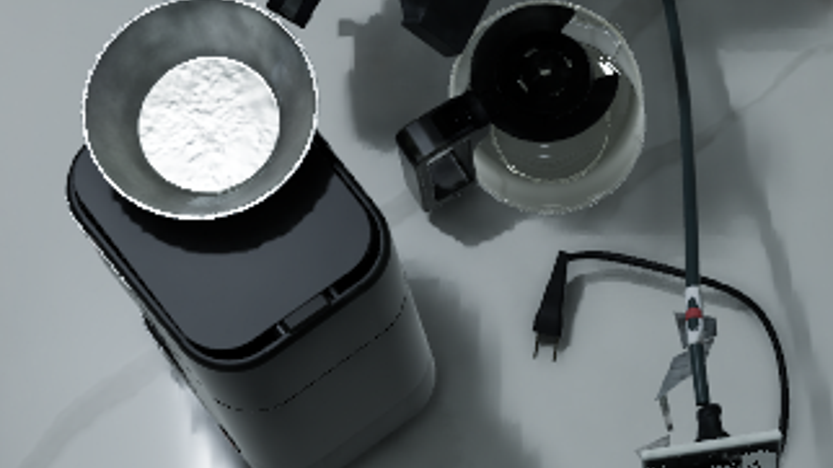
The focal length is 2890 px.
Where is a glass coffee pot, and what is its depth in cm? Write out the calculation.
Position in the image: (518, 76)
Endpoints: (435, 107), (643, 107)
Apparent size = 643 - 435 = 208 px
Physical size ≈ 13.6 cm
Distance = focal length × physical size / apparent size = 2890 × 13.6 / 208 = 189.0 cm
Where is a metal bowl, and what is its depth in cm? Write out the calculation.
Position in the image: (234, 112)
Endpoints: (116, 190), (284, 23)
Apparent size = √((284 - 116)² + (190 - 23)²) = 237 px
Physical size ≈ 13.5 cm
Distance = focal length × physical size / apparent size = 2890 × 13.5 / 237 = 164.6 cm
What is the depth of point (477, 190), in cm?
192.6
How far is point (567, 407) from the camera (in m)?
1.895
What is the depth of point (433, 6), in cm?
171.1
